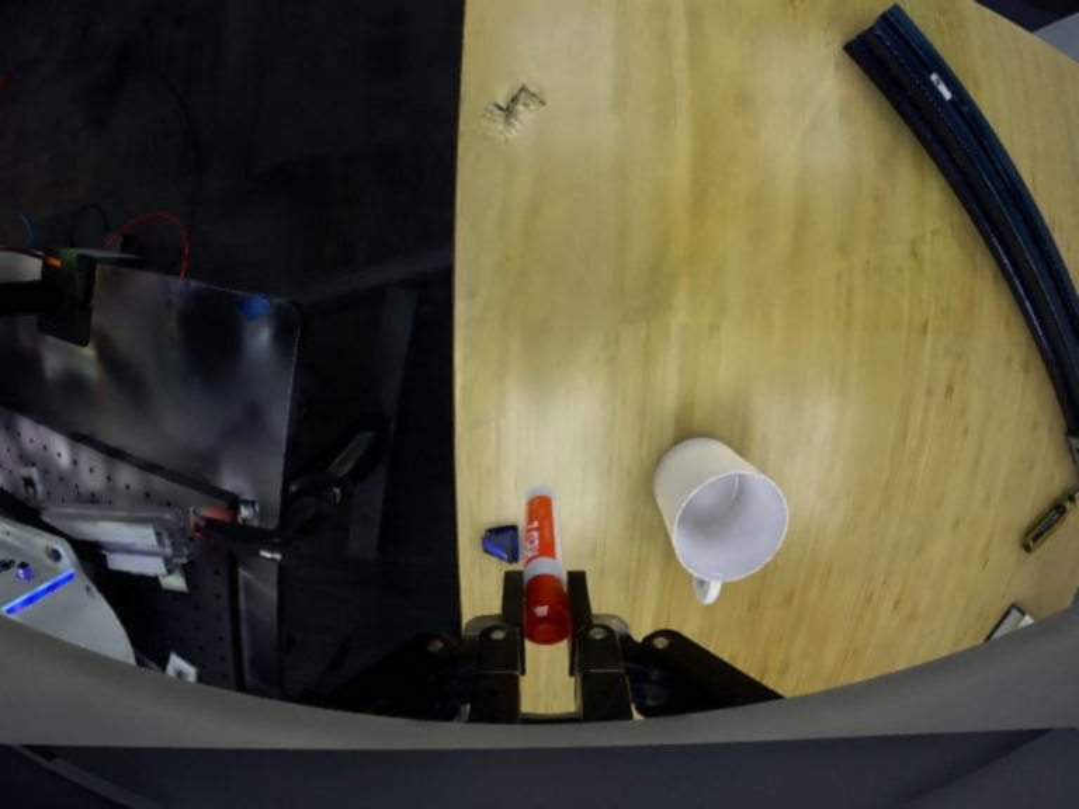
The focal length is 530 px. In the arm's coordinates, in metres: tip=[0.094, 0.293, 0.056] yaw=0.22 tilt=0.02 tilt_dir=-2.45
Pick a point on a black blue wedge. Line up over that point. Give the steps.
Black blue wedge: at (509, 552)
Going straight down, the gripper lands at: (547, 501)
Error right in the image ≈ -0.027 m
Error up in the image ≈ -0.076 m
Image right, in the arm's axes = (cos(yaw), sin(yaw)) = (cos(0.22), sin(0.22)) = (0.976, 0.218)
Image up, in the arm's axes = (-sin(yaw), cos(yaw)) = (-0.218, 0.976)
Move = error right * image right + error up * image up = -0.027 * (0.976, 0.218) + (-0.076) * (-0.218, 0.976) = (-0.010, -0.080) m
Target = tip + move = (0.094, 0.293) + (-0.010, -0.080) = (0.084, 0.213) m
Distance to move = sqrt((-0.010)^2 + (-0.080)^2) = 0.081 m
Lined up to begin with (within 0.02 m)? 0.081 >= 0.02, so no
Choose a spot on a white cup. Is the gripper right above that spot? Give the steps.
White cup: at (717, 524)
Going straight down, the gripper lands at: (547, 501)
Error right in the image ≈ 0.123 m
Error up in the image ≈ -0.052 m
Image right, in the arm's axes = (cos(yaw), sin(yaw)) = (cos(0.22), sin(0.22)) = (0.976, 0.218)
Image up, in the arm's axes = (-sin(yaw), cos(yaw)) = (-0.218, 0.976)
Move = error right * image right + error up * image up = 0.123 * (0.976, 0.218) + (-0.052) * (-0.218, 0.976) = (0.131, -0.024) m
Target = tip + move = (0.094, 0.293) + (0.131, -0.024) = (0.225, 0.269) m
Distance to move = sqrt(0.131^2 + (-0.024)^2) = 0.133 m
Lined up (within 0.02 m)? 0.133 >= 0.02, so no
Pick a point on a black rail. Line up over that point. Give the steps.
Black rail: at (920, 68)
Going straight down, the gripper lands at: (547, 501)
Error right in the image ≈ 0.268 m
Error up in the image ≈ 0.292 m
Image right, in the arm's axes = (cos(yaw), sin(yaw)) = (cos(0.22), sin(0.22)) = (0.976, 0.218)
Image up, in the arm's axes = (-sin(yaw), cos(yaw)) = (-0.218, 0.976)
Move = error right * image right + error up * image up = 0.268 * (0.976, 0.218) + 0.292 * (-0.218, 0.976) = (0.198, 0.343) m
Target = tip + move = (0.094, 0.293) + (0.198, 0.343) = (0.292, 0.636) m
Distance to move = sqrt(0.198^2 + 0.343^2) = 0.396 m
Lined up to begin with (within 0.02 m)? 0.396 >= 0.02, so no
